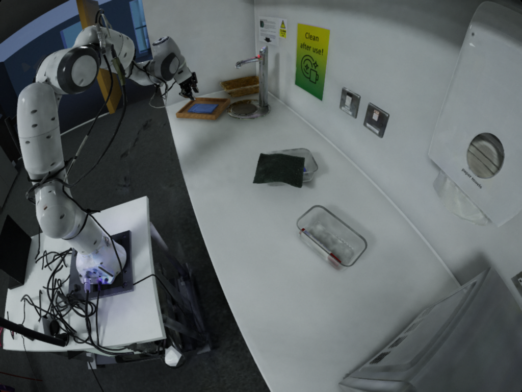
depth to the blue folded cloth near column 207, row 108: 104 cm.
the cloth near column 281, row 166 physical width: 14 cm.
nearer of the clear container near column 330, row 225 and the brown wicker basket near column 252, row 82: The clear container.
